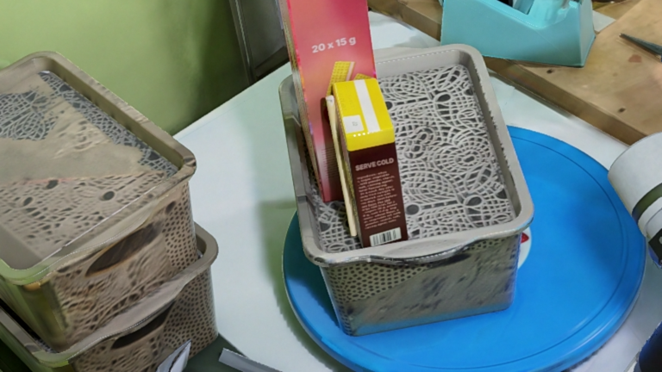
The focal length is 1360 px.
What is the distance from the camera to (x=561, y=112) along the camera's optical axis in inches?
55.95

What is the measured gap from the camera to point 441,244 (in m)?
1.063

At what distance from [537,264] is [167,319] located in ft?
1.071

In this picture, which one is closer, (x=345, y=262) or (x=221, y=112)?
(x=345, y=262)

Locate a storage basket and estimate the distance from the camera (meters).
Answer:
(165,295), 1.141 meters

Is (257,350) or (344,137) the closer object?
(344,137)

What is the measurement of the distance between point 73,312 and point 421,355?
0.945 ft

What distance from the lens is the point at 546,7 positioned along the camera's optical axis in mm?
1444

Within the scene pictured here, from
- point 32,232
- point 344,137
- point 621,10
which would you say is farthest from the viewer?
point 621,10

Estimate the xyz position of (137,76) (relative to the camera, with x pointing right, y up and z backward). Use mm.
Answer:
(-234, 133, -1640)

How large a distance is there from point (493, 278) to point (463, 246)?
2.77 inches

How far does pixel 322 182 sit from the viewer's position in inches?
43.87

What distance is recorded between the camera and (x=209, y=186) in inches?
55.24

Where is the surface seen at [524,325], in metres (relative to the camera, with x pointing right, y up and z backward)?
(0.163, -0.117, -1.141)

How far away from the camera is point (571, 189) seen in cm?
125.0

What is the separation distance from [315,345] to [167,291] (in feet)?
0.531

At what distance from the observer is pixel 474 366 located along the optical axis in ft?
3.662

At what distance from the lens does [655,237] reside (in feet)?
2.797
